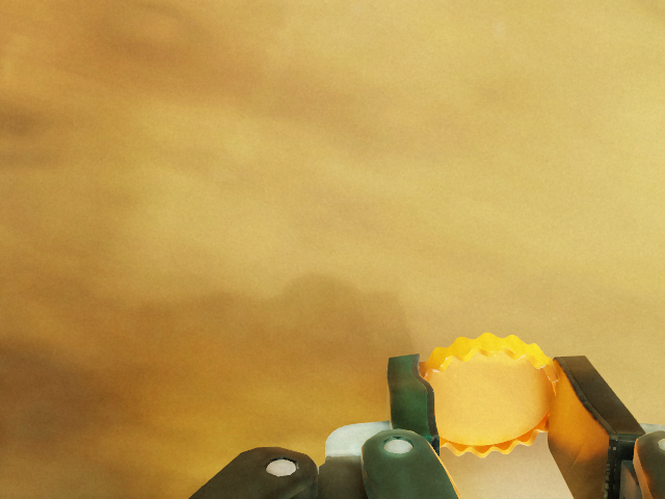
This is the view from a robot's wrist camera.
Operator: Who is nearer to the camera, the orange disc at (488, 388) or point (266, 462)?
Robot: Point (266, 462).
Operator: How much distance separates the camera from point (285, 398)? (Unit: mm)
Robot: 209 mm.
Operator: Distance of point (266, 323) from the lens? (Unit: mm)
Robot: 213 mm.
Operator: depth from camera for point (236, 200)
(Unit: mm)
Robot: 218 mm.
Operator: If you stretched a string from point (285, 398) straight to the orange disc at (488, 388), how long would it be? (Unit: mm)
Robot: 62 mm.
